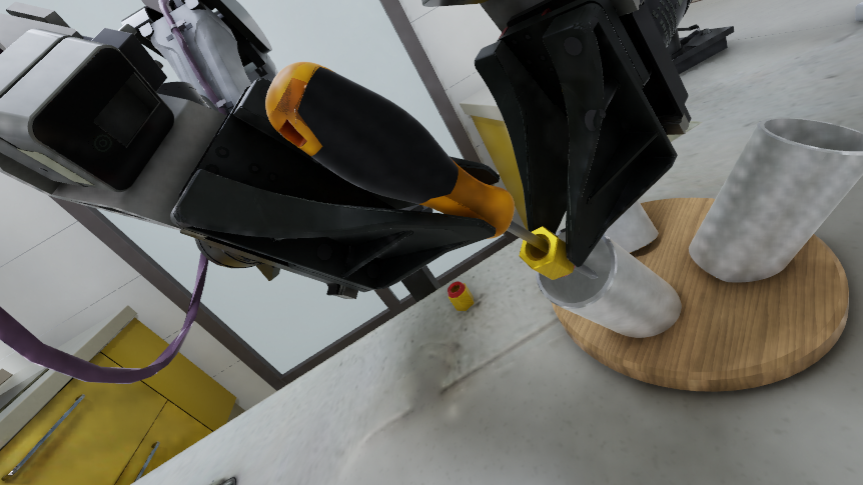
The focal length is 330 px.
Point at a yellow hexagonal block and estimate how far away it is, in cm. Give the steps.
Position in the image: (556, 268)
Opposite edges: (536, 271), (560, 238)
Apparent size = √((560 − 536)² + (271 − 238)²) = 41 px
Physical size ≈ 2.2 cm
Distance from the camera = focal length × physical size ÷ apparent size = 330 × 2.2 ÷ 41 = 17.7 cm
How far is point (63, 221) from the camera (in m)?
1.26
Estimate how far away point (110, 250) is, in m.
1.33
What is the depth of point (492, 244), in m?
1.73
